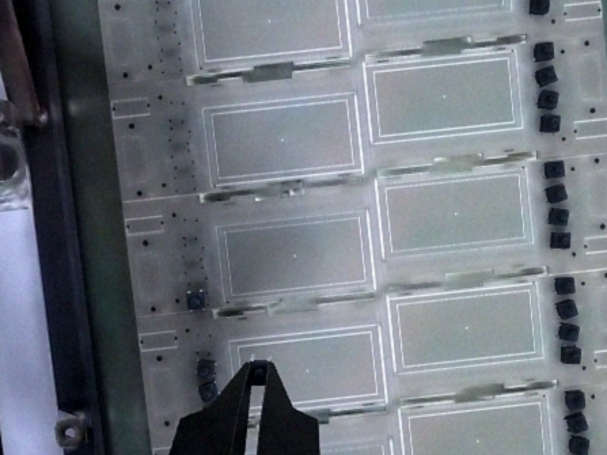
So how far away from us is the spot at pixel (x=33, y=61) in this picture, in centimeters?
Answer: 20.5 cm.
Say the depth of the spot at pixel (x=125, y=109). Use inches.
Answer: I'd say 8.4 in.
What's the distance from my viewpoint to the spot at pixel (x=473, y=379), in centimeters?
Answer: Close to 21.9 cm.
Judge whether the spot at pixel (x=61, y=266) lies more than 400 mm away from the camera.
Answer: nope
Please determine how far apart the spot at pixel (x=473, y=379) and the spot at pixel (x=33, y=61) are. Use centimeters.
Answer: About 20.0 cm, straight-line.
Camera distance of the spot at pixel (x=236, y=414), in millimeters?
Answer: Maybe 122 mm.
